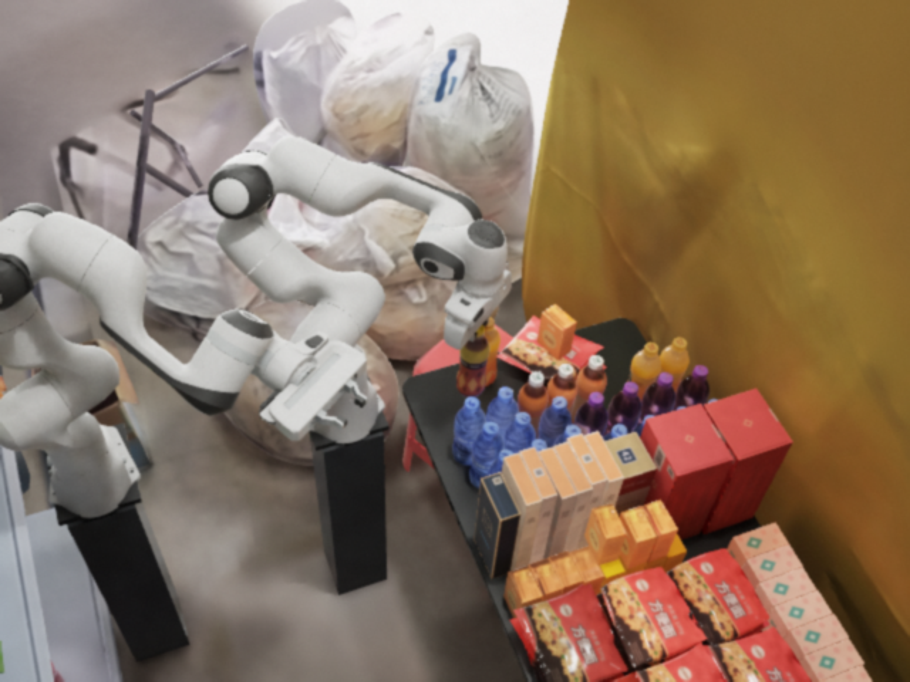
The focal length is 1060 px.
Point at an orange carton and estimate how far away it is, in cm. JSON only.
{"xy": [663, 523], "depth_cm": 201.5}
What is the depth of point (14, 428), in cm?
190.2
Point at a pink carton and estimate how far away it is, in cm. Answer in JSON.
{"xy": [832, 662], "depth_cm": 197.5}
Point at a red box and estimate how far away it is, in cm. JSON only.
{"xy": [696, 466], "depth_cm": 199.8}
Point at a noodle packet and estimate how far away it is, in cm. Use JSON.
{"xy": [705, 584], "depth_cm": 201.2}
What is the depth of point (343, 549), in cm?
271.4
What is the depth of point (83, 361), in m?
1.958
